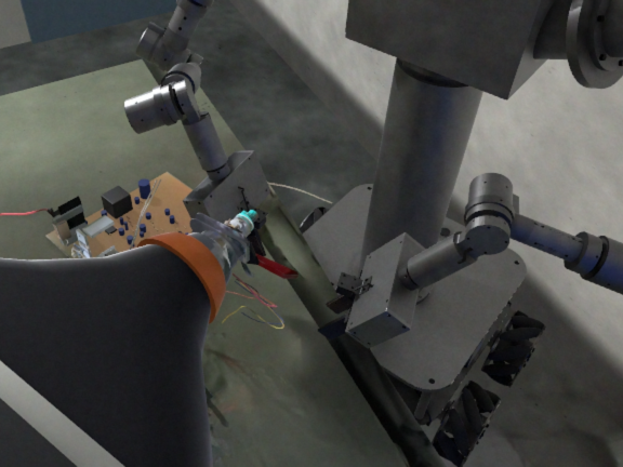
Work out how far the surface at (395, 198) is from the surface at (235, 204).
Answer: 358 mm
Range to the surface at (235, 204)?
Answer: 986 mm
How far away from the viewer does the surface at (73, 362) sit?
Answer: 536 mm
